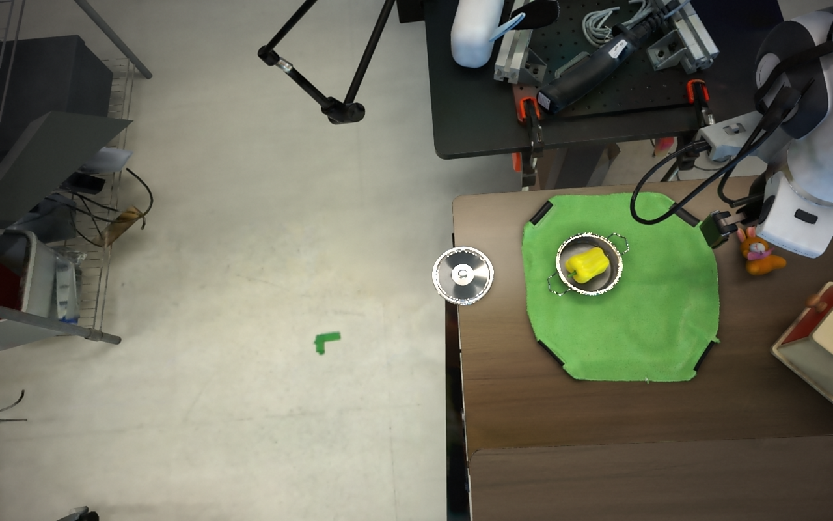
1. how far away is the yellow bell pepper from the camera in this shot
849 millimetres
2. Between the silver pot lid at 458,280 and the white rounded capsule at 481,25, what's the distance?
402 millimetres
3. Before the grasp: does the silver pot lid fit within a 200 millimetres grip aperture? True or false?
true
